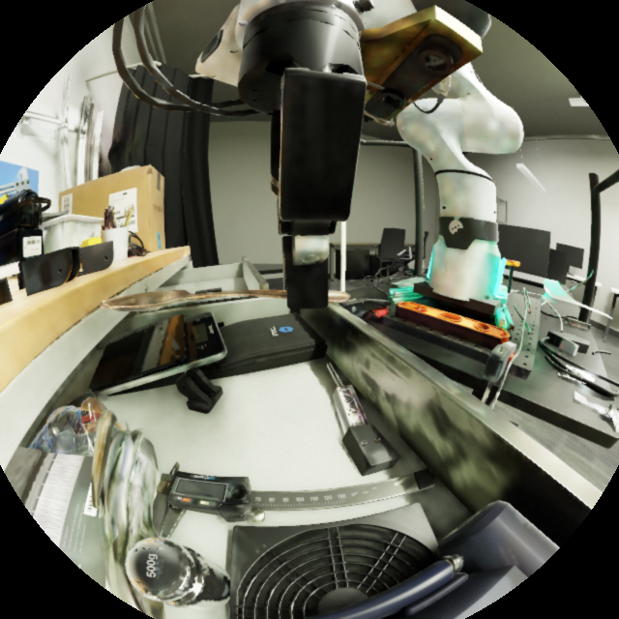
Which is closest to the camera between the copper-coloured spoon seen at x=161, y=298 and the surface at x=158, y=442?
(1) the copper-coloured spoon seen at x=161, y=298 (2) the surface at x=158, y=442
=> (1)
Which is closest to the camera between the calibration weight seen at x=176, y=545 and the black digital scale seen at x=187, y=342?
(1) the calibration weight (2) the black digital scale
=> (1)
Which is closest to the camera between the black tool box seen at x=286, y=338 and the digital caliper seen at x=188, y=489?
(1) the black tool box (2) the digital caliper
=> (2)
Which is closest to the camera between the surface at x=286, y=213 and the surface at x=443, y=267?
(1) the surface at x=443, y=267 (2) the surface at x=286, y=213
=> (2)
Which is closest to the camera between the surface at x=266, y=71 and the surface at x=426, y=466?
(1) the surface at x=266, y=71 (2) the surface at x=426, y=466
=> (1)
